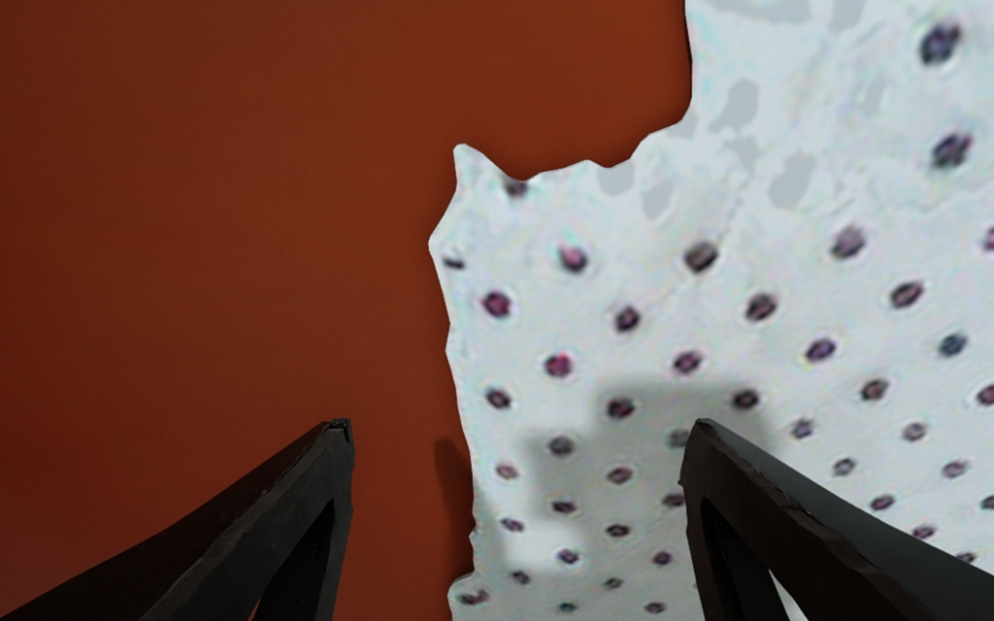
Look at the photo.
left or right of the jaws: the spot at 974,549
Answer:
right
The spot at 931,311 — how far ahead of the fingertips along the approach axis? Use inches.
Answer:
1.3
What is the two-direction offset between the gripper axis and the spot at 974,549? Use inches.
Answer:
right: 5.7, down: 3.0
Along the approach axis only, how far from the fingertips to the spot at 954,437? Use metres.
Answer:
0.033
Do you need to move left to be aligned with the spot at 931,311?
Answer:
nope
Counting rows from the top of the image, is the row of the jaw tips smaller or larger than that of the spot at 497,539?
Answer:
smaller
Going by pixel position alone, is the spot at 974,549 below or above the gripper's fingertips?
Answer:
below
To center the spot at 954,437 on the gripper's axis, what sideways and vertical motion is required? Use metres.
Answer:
right: 0.118, down: 0.029
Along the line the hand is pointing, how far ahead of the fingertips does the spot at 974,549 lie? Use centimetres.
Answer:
3.3
